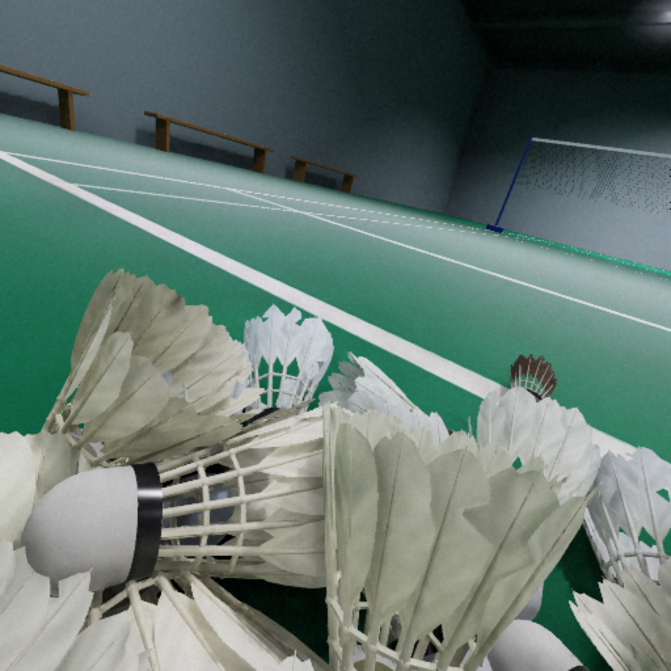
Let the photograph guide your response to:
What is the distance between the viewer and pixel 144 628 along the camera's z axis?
0.211 feet

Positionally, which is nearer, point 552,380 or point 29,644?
point 29,644

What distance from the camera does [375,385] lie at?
151 mm

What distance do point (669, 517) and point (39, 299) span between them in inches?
15.11

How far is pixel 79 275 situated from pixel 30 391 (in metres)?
0.18

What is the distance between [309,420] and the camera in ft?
0.38

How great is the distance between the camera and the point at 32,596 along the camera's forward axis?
65mm

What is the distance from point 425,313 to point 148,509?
411 millimetres

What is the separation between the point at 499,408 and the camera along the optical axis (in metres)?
0.16

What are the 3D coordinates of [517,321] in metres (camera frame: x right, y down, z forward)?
(0.280, -0.021, 0.521)

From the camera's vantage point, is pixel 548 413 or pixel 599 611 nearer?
pixel 599 611

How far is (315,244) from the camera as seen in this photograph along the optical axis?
0.74 m

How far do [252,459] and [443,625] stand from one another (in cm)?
8.4

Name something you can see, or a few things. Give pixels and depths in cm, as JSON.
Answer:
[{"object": "dark brown shuttlecock", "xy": [534, 368], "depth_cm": 26.9}, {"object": "cream shuttlecock", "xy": [119, 414], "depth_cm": 9.2}]

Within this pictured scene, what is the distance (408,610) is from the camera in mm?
65

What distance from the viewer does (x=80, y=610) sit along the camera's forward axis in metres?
0.06

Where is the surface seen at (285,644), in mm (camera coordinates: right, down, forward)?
(-11, 65, 71)

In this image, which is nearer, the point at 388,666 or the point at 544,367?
the point at 388,666
